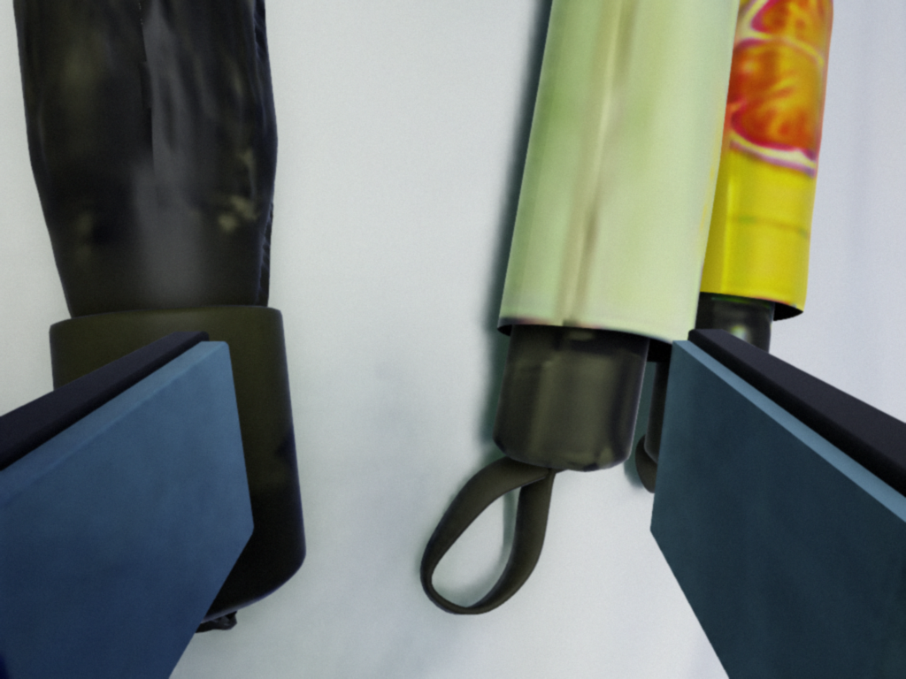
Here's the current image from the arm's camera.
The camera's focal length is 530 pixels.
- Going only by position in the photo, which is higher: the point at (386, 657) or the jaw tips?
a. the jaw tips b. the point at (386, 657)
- a
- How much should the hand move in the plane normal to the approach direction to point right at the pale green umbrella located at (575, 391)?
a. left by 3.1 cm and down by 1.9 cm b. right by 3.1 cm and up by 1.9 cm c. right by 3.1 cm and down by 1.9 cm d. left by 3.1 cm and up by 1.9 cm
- c
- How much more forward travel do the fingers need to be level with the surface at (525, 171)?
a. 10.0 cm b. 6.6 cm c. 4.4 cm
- a
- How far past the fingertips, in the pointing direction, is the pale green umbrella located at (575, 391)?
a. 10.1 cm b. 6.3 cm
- b
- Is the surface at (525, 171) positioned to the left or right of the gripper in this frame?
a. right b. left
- a
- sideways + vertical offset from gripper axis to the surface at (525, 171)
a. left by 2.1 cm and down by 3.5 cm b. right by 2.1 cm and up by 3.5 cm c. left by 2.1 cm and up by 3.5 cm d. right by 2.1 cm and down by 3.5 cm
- b
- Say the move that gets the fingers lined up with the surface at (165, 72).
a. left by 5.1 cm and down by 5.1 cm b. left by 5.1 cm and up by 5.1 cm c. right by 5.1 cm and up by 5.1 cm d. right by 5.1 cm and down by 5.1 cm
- b
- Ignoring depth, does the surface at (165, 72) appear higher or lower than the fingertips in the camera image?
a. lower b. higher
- b
